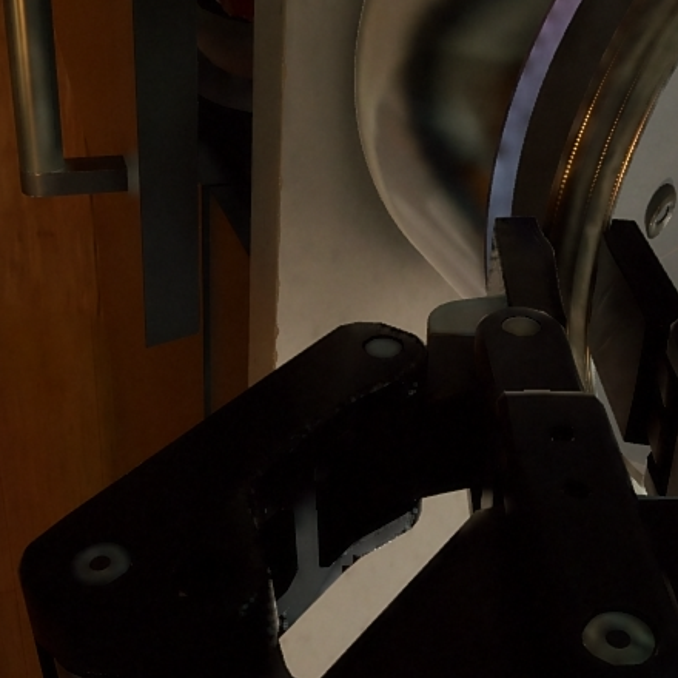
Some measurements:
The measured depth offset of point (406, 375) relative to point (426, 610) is 3cm.
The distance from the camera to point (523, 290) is 14cm.
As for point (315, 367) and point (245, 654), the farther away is point (315, 367).
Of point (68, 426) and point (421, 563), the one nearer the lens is point (421, 563).
